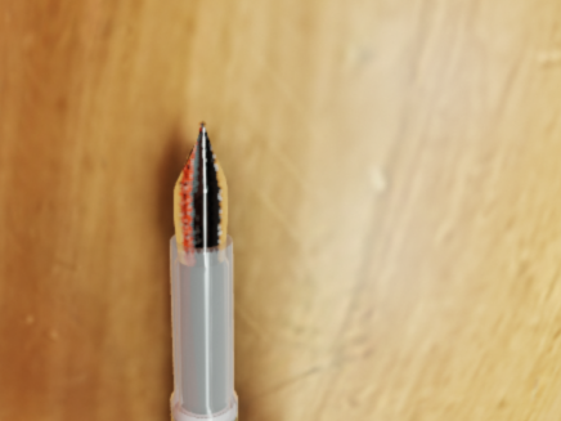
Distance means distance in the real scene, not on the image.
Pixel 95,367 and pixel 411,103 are 70 mm apart.
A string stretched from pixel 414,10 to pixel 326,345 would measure 58 mm.
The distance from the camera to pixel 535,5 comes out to 82 mm.
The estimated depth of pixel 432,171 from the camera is 90 mm.
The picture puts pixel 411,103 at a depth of 85 mm.
